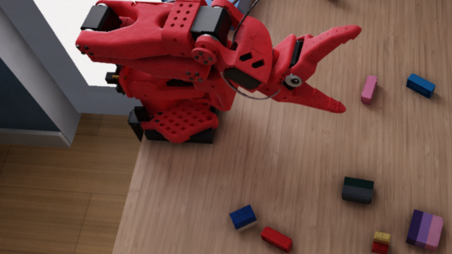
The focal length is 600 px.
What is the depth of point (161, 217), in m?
0.651
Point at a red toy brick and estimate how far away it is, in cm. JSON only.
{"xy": [278, 240], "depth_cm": 60.9}
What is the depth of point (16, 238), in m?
1.444
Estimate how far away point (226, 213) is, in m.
0.647
